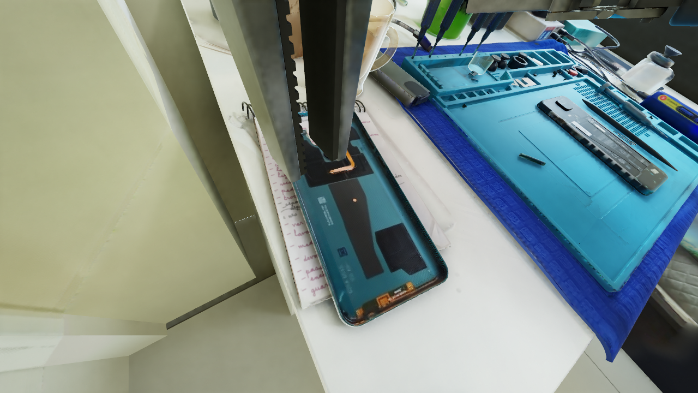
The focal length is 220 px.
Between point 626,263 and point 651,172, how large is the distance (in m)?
0.175

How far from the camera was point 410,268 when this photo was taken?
0.146 metres

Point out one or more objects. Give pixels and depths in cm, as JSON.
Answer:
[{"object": "blue cloth", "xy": [611, 318], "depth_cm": 16.4}, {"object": "grey usb hub", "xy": [413, 94], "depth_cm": 23.7}, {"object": "screwdriver", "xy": [456, 6], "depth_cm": 24.4}, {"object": "clear small cup", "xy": [477, 62], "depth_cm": 31.3}, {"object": "phone back cover", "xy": [355, 225], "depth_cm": 15.3}]

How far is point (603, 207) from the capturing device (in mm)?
230

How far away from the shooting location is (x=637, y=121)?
37.3 centimetres

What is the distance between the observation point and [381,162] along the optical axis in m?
0.182

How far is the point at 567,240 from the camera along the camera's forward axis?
18.8 cm

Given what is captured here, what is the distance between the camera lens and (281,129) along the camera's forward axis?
7.1 cm

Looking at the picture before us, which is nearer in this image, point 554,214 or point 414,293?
point 414,293

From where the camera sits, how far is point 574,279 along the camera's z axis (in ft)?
0.567

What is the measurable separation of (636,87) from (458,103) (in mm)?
474

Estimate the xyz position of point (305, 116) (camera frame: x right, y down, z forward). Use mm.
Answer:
(-38, -69, 194)

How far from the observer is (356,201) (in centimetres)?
16.3

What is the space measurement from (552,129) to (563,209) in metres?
0.140

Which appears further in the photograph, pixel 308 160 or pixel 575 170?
pixel 575 170

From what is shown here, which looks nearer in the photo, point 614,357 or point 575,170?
point 614,357

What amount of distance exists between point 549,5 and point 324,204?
0.695 feet

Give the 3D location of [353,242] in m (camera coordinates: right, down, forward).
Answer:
(0.003, 0.030, 0.146)
